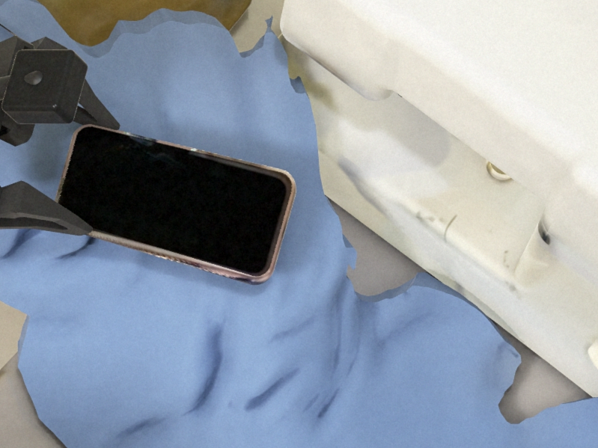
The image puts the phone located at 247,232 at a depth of 1.7 m.
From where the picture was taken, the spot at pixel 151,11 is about 1.9 m away.
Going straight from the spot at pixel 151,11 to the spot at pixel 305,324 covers 0.3 m.
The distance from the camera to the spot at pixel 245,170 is 1.7 m.
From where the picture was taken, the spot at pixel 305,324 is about 1.8 m away.
